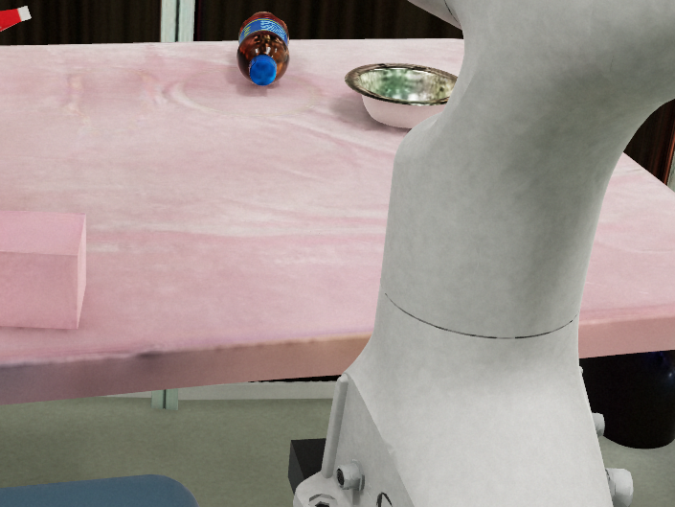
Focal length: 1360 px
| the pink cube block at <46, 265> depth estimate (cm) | 96.3 |
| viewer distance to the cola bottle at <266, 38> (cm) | 148.0 |
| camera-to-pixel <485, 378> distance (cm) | 70.5 |
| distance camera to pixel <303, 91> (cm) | 150.4 |
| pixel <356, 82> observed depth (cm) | 142.4 |
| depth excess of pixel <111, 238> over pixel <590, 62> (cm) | 55.4 |
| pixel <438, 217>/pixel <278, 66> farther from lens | pixel <278, 66> |
